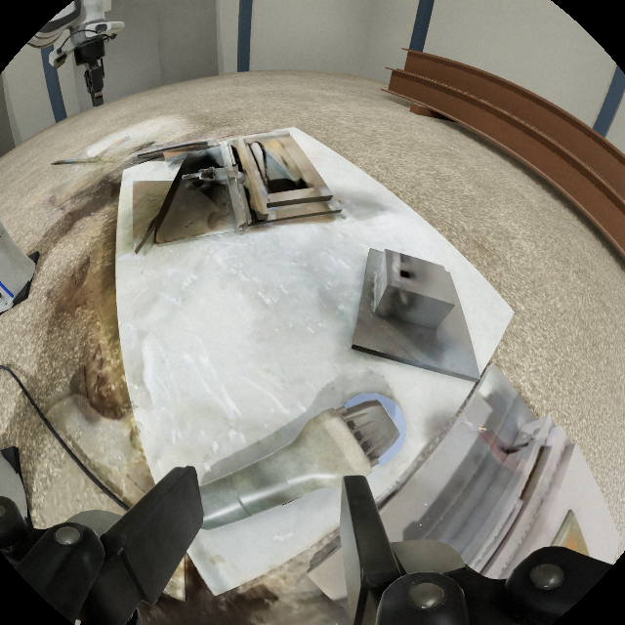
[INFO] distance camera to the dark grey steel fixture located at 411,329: 402 mm.
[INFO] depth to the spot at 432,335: 400 mm.
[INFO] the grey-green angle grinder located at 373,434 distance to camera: 246 mm.
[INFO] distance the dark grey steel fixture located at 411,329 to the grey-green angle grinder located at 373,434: 205 mm.
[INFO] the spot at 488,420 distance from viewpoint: 324 mm.
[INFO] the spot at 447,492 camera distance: 264 mm.
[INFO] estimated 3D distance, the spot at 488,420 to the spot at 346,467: 253 mm.
